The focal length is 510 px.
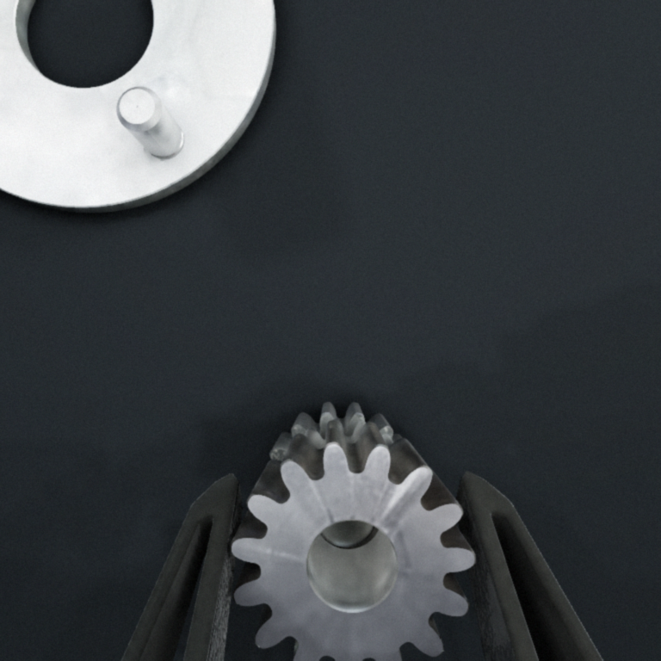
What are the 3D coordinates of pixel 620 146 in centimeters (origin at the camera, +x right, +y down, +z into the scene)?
(10.8, -6.8, 18.9)

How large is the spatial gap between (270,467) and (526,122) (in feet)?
0.523

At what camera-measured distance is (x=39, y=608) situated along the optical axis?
0.185 meters

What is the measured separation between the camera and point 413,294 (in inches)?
7.38

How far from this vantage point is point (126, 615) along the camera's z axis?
0.185 m

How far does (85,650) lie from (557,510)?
0.179m

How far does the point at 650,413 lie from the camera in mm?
186

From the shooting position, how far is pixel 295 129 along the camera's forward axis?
190mm

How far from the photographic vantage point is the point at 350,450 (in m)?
0.105

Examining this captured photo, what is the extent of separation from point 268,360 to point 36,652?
0.135 metres

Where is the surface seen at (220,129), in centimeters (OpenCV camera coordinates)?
(-3.9, -7.2, 18.2)

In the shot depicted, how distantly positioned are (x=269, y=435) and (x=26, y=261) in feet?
0.365

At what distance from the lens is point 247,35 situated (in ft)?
0.599

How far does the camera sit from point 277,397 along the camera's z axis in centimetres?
18.7
